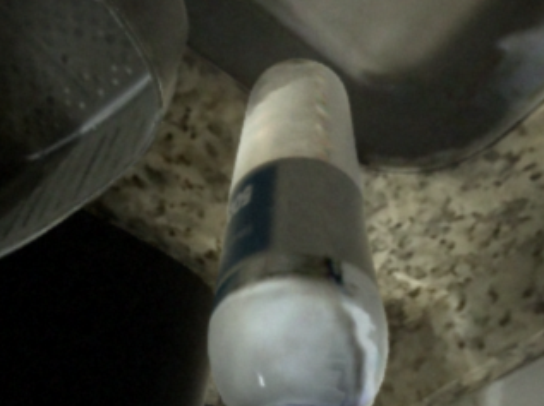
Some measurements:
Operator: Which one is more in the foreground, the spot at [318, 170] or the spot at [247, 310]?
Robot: spot at [247, 310]
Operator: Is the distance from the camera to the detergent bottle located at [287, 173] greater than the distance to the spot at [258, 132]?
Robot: No.
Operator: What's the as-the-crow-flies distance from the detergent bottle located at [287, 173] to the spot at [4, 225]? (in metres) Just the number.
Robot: 0.199
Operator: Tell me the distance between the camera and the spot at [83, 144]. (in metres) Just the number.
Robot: 0.311
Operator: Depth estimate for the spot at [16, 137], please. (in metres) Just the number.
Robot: 0.333
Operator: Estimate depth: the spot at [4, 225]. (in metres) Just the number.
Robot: 0.287
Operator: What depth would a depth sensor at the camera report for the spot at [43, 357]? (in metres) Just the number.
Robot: 0.265
